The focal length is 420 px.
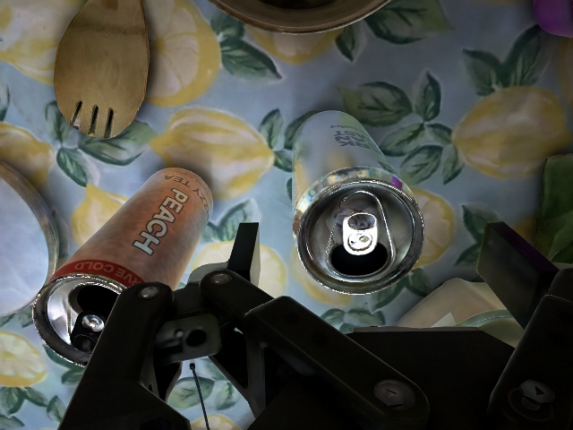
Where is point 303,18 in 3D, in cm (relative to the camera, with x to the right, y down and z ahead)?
(1.1, -12.1, 25.6)

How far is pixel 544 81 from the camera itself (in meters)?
0.291

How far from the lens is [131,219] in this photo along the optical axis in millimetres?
229

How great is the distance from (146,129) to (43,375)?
0.276 metres

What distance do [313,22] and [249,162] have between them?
0.113 metres

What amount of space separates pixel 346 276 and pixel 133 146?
0.686ft

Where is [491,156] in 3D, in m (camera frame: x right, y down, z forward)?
(0.155, -0.044, 0.315)

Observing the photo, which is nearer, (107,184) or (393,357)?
(393,357)

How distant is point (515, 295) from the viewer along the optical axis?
13.5 cm

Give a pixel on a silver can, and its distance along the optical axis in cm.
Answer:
(334, 189), 17.0 cm

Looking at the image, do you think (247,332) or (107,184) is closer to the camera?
(247,332)

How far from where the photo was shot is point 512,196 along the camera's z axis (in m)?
0.328

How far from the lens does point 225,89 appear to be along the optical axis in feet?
0.976

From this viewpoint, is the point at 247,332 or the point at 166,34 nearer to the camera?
the point at 247,332

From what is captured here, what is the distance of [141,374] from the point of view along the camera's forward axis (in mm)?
84

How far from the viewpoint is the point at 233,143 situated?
12.33 inches

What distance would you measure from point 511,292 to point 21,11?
33.1 centimetres

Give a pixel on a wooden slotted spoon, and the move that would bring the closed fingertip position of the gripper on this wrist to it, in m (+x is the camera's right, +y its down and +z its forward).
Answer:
(108, 35), offset (-0.151, -0.126, 0.105)

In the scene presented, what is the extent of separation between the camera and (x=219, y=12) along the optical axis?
27.8cm
